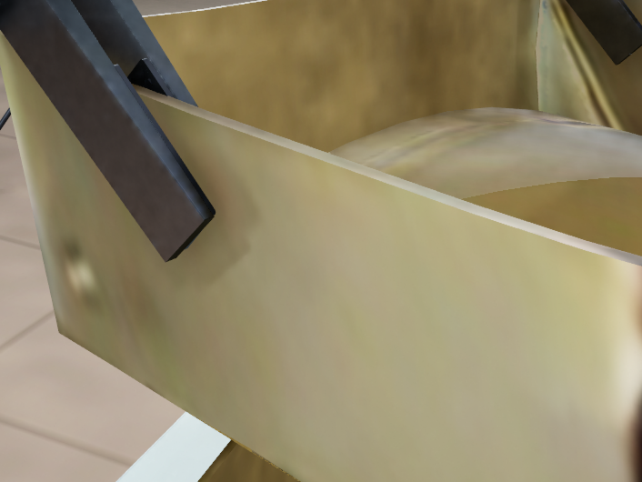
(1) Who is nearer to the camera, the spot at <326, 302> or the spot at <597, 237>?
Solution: The spot at <326, 302>.
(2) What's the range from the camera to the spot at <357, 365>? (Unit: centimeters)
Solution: 24.9cm.
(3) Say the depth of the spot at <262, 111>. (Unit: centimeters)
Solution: 41.6cm.
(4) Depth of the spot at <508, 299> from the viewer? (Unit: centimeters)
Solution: 21.4cm.
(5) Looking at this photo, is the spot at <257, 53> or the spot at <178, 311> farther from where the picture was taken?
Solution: The spot at <257, 53>.
